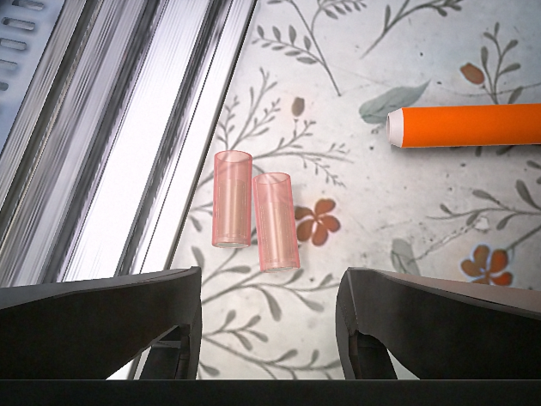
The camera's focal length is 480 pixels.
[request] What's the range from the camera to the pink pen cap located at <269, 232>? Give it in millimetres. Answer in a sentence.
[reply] Judging by eye, the pink pen cap located at <269, 232> is 173 millimeters from the camera.
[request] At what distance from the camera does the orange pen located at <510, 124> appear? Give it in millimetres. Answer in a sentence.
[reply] From the lens, the orange pen located at <510, 124> is about 172 millimeters away.
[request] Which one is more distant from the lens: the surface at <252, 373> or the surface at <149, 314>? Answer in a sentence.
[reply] Looking at the surface at <252, 373> and the surface at <149, 314>, the one further back is the surface at <252, 373>.
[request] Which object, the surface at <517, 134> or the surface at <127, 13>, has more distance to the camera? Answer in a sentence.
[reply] Of the surface at <517, 134> and the surface at <127, 13>, the one farther from the camera is the surface at <127, 13>.
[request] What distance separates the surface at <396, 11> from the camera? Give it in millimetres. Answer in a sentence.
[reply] From the lens, the surface at <396, 11> is about 205 millimeters away.
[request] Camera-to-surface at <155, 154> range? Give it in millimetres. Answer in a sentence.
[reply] The surface at <155, 154> is at a depth of 204 millimeters.
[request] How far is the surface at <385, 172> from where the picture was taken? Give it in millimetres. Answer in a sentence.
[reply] Along the camera's viewing axis, the surface at <385, 172> is 189 millimeters out.
